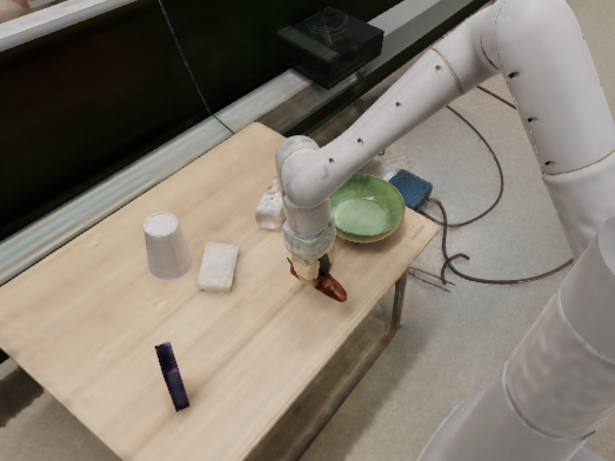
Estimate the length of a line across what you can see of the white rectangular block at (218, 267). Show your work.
True span ≈ 7.4 cm
Opposite edges: (201, 264), (236, 270)
Span in the image = √((236 - 201)² + (270 - 264)²) = 36 px
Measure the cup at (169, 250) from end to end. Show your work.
True span ≈ 14.6 cm
Opposite edges: (166, 211), (172, 281)
Span in the image = √((172 - 166)² + (281 - 211)²) = 70 px
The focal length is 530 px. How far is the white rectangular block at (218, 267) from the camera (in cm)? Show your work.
Distance from the camera = focal length · true span / span in the image = 530 · 7.4 / 36 = 108.9 cm
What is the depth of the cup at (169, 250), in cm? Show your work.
Distance from the camera = focal length · true span / span in the image = 530 · 14.6 / 70 = 110.5 cm
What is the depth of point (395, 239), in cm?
124.8
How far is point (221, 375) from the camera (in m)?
0.974
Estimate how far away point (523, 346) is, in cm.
74.1
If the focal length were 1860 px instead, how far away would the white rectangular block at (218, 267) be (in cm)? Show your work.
Distance from the camera = focal length · true span / span in the image = 1860 · 7.4 / 36 = 382.3 cm
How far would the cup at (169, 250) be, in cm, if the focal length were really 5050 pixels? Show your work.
Distance from the camera = focal length · true span / span in the image = 5050 · 14.6 / 70 = 1053.3 cm
